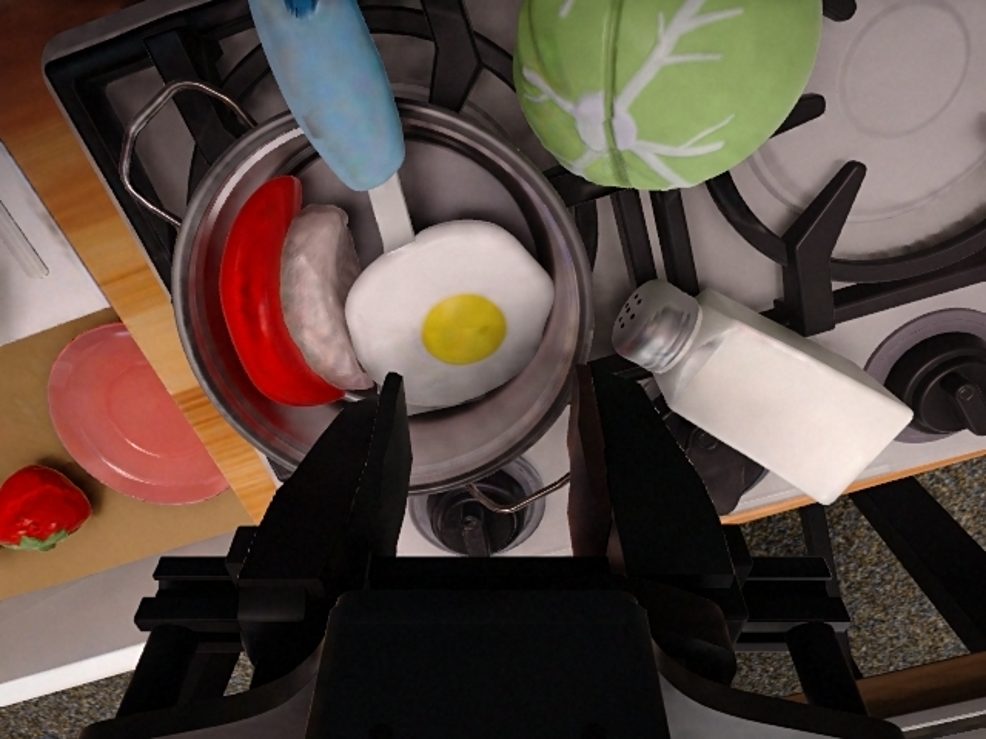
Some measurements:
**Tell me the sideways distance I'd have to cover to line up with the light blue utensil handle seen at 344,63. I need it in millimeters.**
Approximately 24mm left.

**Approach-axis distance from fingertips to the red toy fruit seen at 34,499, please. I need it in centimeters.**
10.6cm along the approach axis.

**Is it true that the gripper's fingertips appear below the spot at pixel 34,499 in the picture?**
No.

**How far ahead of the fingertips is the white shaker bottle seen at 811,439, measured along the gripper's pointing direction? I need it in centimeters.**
Around 2.9cm forward.

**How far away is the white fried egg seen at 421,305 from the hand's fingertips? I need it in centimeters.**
4.4cm from the fingertips.

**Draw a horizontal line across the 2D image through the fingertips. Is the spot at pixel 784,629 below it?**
Yes.

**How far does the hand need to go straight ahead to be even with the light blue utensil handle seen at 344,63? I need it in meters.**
Still 0.025m.

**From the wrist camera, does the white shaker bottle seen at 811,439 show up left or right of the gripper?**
The answer is right.

